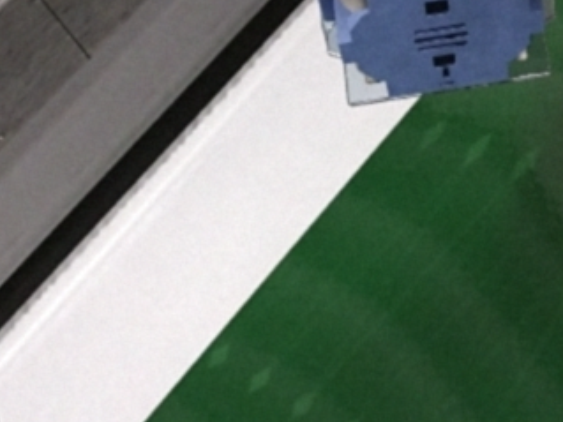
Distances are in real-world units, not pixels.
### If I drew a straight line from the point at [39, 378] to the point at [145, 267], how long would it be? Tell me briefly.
My estimate is 5.4 centimeters.

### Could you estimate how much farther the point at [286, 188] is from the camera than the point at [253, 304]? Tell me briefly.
Looks like 14.4 centimeters.

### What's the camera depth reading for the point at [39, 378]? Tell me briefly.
41.5 centimeters, roughly.

